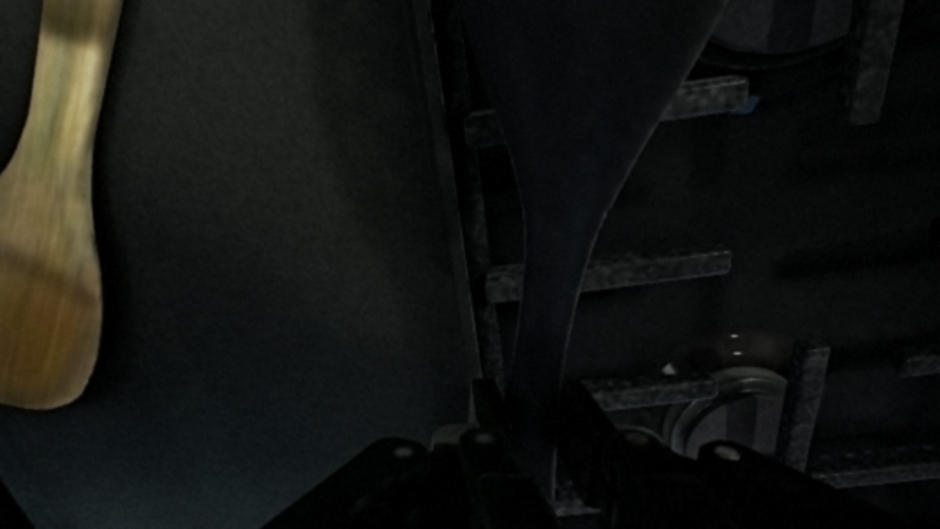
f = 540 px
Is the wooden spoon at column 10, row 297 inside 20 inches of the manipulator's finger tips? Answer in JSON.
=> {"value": true}
